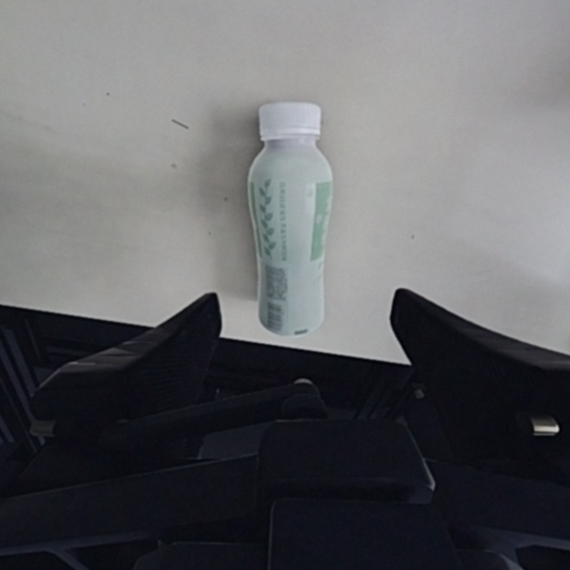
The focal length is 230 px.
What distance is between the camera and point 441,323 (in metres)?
0.085

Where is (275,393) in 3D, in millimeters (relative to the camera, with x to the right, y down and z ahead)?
(-2, 20, 46)

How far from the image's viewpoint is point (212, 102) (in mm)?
161

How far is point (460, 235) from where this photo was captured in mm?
214

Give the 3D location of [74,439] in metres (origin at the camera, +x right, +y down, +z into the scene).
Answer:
(-0.056, 0.040, 0.065)

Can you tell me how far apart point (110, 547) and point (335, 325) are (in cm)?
24.1

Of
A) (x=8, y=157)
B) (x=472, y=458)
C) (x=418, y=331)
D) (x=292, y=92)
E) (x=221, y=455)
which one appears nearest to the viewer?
(x=472, y=458)

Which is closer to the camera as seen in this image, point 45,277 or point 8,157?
point 8,157

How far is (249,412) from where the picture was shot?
0.047 metres

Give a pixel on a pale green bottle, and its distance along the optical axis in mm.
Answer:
[280,188], 136 mm

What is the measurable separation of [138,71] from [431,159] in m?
0.237

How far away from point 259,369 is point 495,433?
1.191 ft

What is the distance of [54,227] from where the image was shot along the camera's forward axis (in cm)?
21.3

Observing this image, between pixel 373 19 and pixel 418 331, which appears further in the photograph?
pixel 373 19

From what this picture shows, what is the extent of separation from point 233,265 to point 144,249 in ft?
0.290

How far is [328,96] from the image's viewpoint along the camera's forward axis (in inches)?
6.22

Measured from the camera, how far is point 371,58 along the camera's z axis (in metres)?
0.146

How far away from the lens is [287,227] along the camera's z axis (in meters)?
0.149
